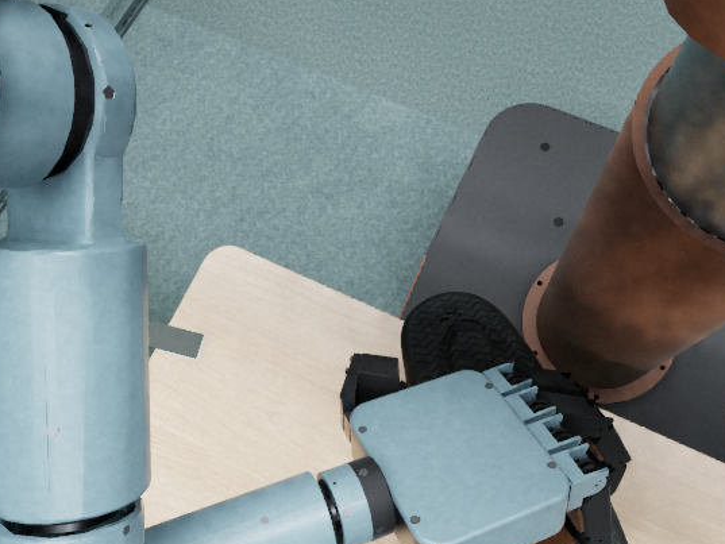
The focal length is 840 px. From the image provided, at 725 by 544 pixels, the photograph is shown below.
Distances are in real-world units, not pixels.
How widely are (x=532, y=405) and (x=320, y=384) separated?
27.1 centimetres

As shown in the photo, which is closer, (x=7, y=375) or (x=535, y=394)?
(x=7, y=375)

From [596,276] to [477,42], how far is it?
89.3 cm

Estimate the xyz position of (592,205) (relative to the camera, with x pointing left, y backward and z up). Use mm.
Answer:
(-178, -639, 52)

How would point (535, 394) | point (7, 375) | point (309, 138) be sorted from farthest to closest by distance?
point (309, 138)
point (535, 394)
point (7, 375)

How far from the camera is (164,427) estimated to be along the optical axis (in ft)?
2.420

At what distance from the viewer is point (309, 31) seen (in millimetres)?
1499

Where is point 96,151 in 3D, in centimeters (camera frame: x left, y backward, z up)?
(10.2, -32.5, 4.7)

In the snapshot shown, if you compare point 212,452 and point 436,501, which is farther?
point 212,452

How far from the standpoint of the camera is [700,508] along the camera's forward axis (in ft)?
2.228

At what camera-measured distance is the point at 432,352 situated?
613 mm

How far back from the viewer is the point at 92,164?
0.326 metres

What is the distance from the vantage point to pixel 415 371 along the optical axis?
1.992 feet

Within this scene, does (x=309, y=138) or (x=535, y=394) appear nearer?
(x=535, y=394)

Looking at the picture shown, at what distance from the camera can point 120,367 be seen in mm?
340

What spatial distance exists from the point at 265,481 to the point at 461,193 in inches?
20.59

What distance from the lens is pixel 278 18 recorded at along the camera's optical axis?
4.960 feet

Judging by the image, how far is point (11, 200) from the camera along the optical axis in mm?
354

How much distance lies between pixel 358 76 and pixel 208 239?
388 millimetres

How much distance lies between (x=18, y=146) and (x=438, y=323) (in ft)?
1.258

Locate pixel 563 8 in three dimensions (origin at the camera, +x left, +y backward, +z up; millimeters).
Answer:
(-363, -1463, 474)

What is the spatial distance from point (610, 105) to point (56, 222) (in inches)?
48.48

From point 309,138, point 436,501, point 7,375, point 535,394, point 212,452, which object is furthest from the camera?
point 309,138
